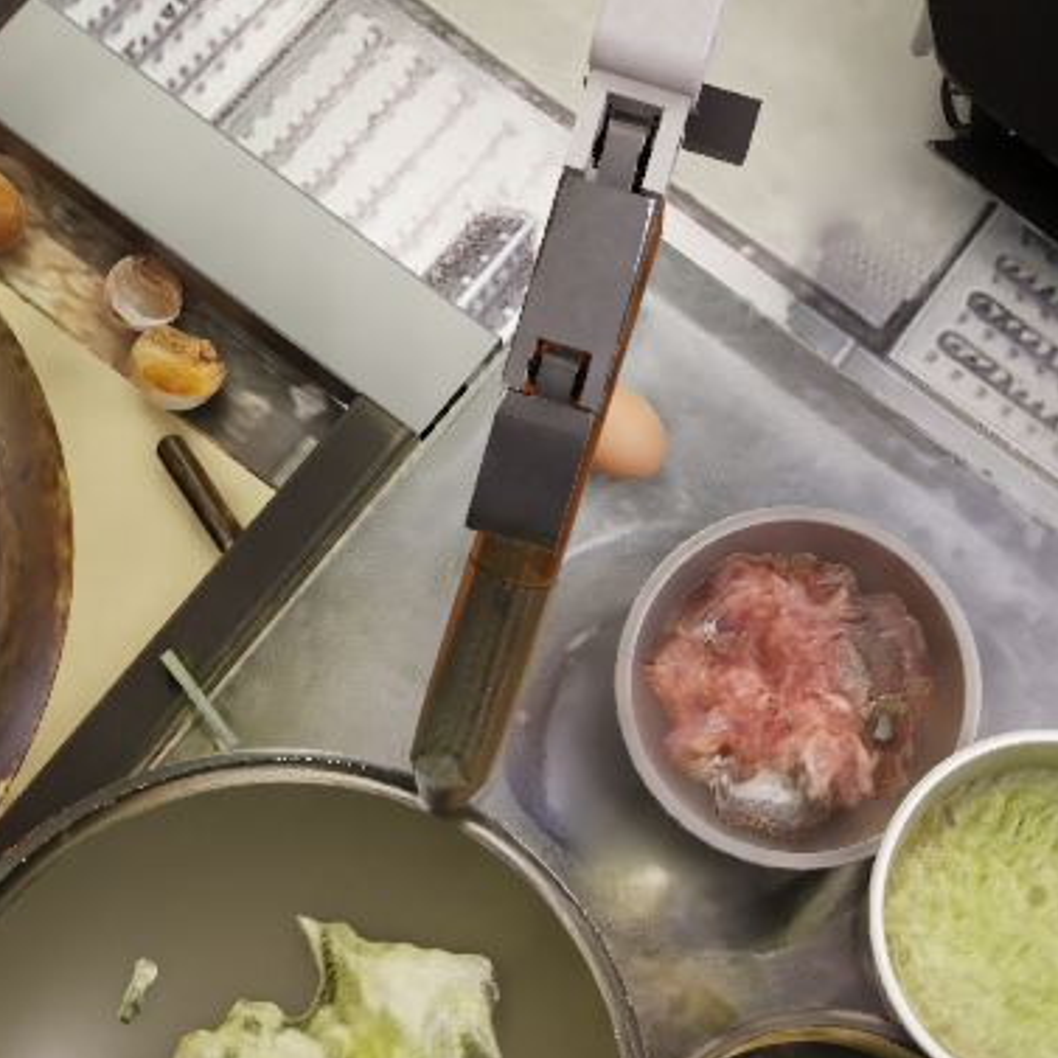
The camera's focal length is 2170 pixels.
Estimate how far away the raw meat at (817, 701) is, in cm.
103.8
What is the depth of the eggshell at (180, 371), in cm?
107.3
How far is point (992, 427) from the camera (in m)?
1.93
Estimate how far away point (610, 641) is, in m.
1.05
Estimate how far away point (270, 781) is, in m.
0.86
